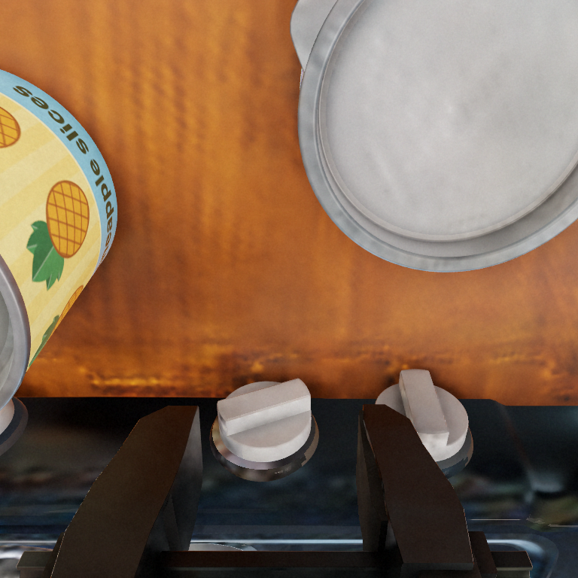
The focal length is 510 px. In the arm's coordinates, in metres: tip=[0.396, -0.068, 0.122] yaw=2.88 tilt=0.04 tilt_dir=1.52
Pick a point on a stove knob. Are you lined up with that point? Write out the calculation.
Stove knob: at (269, 415)
Where the gripper would land: (282, 354)
Gap right in the picture ≈ -0.003 m
Gap up in the picture ≈ -0.005 m
Picture right, in the arm's axes = (cos(yaw), sin(yaw)) = (cos(2.88), sin(2.88)) = (-0.966, 0.259)
Picture up, in the arm's axes = (-sin(yaw), cos(yaw)) = (-0.259, -0.966)
Move = gap right * picture right + gap up * picture up = -0.003 * (-0.966, 0.259) + (-0.005) * (-0.259, -0.966) = (0.004, 0.004) m
New position = tip + move = (0.396, -0.068) + (0.004, 0.004) = (0.400, -0.064) m
Distance to move = sqrt(0.004^2 + 0.004^2) = 0.006 m
Lined up (within 0.02 m)? 0.006 < 0.02, so yes
